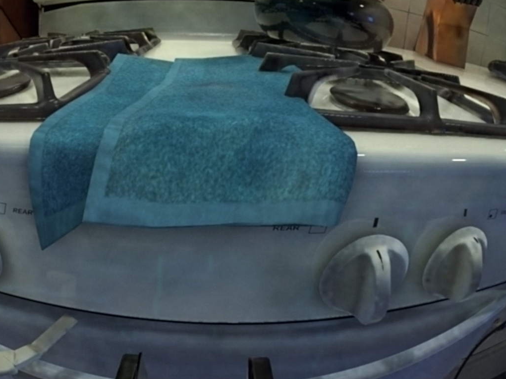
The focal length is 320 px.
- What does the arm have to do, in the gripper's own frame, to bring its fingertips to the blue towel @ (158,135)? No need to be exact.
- left: 2 cm, then up: 8 cm, then forward: 6 cm
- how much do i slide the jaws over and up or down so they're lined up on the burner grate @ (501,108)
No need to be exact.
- right: 28 cm, then up: 9 cm
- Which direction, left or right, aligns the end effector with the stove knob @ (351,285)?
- right
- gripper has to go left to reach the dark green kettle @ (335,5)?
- no
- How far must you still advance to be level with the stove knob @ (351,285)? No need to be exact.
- 6 cm
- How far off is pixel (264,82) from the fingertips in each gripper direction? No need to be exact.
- right: 4 cm, then up: 10 cm, then forward: 18 cm
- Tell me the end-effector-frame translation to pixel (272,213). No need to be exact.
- right: 3 cm, then up: 5 cm, then forward: 4 cm
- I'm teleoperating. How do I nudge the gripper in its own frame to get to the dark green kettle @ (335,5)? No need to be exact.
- right: 15 cm, then up: 20 cm, then forward: 30 cm
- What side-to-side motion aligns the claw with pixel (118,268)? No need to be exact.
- left: 5 cm
